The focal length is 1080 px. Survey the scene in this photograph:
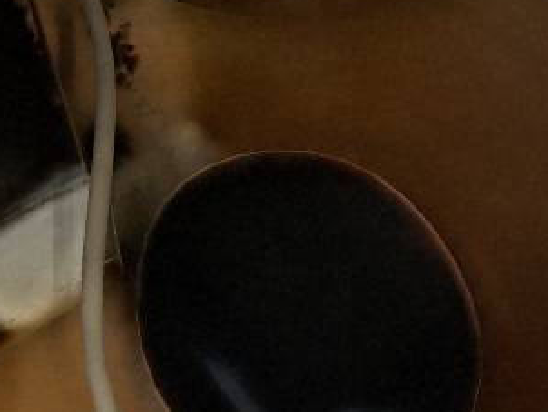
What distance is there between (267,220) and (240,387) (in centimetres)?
2.8

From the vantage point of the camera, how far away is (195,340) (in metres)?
0.163

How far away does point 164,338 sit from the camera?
6.50 inches

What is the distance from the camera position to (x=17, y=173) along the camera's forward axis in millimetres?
182

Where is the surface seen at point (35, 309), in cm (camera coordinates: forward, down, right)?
(18.0, 1.7, -4.0)

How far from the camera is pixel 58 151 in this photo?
0.183 meters

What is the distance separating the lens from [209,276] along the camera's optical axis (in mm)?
167

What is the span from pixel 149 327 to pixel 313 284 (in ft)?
0.087

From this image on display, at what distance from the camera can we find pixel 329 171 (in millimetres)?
178

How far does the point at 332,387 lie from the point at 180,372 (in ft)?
0.076

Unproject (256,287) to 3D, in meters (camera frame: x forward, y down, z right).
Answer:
(0.165, 0.012, -0.003)

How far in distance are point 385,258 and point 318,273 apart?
0.035 feet

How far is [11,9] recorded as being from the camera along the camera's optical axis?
0.494 ft

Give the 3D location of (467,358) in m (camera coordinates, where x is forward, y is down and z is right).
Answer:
(0.164, 0.023, 0.029)

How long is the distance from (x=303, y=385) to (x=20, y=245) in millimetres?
59

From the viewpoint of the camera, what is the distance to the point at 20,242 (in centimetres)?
18.5

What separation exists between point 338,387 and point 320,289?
0.016 meters

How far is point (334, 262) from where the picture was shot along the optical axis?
167 millimetres
